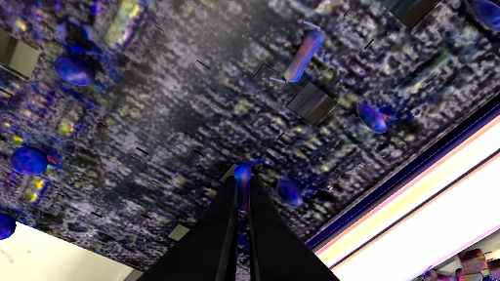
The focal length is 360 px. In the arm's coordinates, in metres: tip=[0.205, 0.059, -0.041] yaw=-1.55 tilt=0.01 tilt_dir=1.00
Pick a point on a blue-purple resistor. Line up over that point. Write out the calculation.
Blue-purple resistor: at (304, 53)
Spot straight below the gripper: (244, 151)
Gap right in the image ≈ 0.019 m
Gap up in the image ≈ 0.041 m
Image right, in the arm's axes = (cos(yaw), sin(yaw)) = (cos(-1.55), sin(-1.55)) = (0.021, -1.000)
Image up, in the arm's axes = (-sin(yaw), cos(yaw)) = (1.000, 0.021)
Move = gap right × image right + gap up × image up = 0.019 × (0.021, -1.000) + 0.041 × (1.000, 0.021) = (0.041, -0.018) m
Goal = tip + move = (0.205, 0.059) + (0.041, -0.018) = (0.246, 0.041) m
Distance to move = √(0.041² + (-0.018)²) = 0.045 m
Lined up to begin with (within 0.02 m)? 0.045 ≥ 0.02, so no
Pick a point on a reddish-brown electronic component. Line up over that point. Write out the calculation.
Reddish-brown electronic component: at (476, 258)
Spot straight below the gripper: (244, 151)
Gap right in the image ≈ 0.099 m
Gap up in the image ≈ -0.049 m
Image right, in the arm's axes = (cos(yaw), sin(yaw)) = (cos(-1.55), sin(-1.55)) = (0.021, -1.000)
Image up, in the arm's axes = (-sin(yaw), cos(yaw)) = (1.000, 0.021)
Move = gap right × image right + gap up × image up = 0.099 × (0.021, -1.000) + (-0.049) × (1.000, 0.021) = (-0.047, -0.100) m
Goal = tip + move = (0.205, 0.059) + (-0.047, -0.100) = (0.158, -0.041) m
Distance to move = √((-0.047)² + (-0.100)²) = 0.110 m
Lined up to begin with (within 0.02 m)? 0.110 ≥ 0.02, so no
